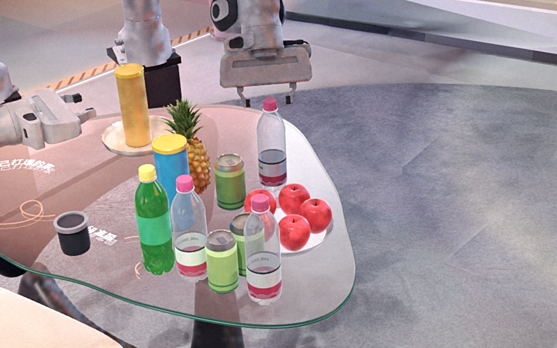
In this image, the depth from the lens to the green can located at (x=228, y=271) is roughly 145 centimetres.
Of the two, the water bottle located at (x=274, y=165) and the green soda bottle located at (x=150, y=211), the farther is the water bottle.
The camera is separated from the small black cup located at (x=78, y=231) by 157 centimetres.
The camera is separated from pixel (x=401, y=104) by 304 centimetres.
